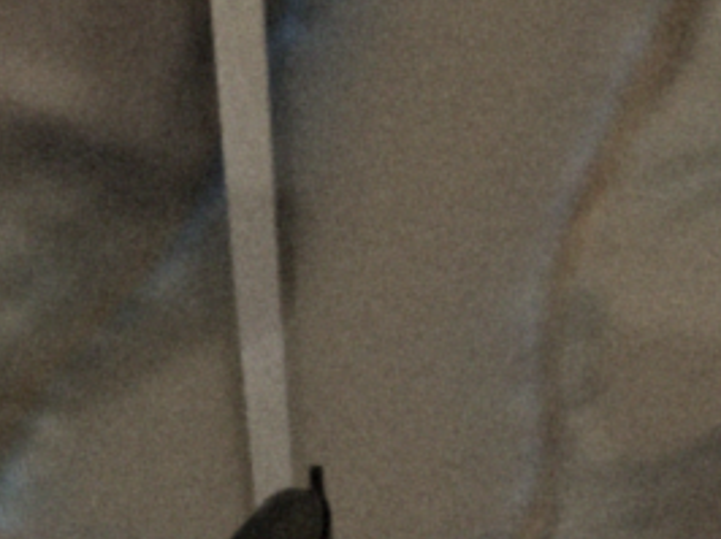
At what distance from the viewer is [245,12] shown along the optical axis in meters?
0.157

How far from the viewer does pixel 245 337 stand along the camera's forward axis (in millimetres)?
186

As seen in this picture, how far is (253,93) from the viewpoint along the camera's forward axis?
16.4cm

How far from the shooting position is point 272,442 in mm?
198

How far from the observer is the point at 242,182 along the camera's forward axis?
171 mm

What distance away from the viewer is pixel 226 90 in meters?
0.164

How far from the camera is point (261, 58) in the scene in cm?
16.1
